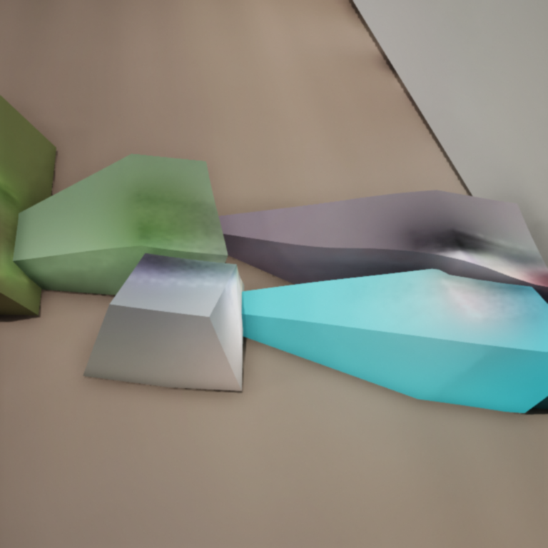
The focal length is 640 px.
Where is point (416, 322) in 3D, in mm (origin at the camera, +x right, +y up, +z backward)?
(47, -16, -212)

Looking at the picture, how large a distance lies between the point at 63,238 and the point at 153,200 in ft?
0.117

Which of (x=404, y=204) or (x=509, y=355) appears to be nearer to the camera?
(x=509, y=355)

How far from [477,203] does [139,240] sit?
4.91 inches

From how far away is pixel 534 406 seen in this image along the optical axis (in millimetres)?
225

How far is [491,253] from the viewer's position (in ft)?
0.724

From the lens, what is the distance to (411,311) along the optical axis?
0.214 metres

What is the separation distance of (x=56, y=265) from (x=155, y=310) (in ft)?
0.211

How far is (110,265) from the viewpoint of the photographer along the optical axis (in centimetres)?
23.4

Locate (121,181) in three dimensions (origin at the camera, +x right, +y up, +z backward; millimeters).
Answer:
(-59, 36, -249)

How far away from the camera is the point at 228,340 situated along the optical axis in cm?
20.7

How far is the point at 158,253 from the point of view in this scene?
0.746 ft

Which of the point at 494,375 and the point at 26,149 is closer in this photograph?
the point at 494,375

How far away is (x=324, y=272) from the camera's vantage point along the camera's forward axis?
0.246 m

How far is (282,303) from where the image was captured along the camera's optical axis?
9.00 inches

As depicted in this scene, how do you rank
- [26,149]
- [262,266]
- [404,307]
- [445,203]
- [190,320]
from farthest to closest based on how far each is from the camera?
[26,149], [262,266], [445,203], [404,307], [190,320]

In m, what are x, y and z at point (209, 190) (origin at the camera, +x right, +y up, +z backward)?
(-0.024, 0.032, -0.244)

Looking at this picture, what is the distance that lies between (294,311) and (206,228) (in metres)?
0.044

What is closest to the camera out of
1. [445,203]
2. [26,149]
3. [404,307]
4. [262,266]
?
[404,307]

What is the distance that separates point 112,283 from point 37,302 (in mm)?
29

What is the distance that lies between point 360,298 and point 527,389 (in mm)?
62

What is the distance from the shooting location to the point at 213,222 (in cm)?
23.4
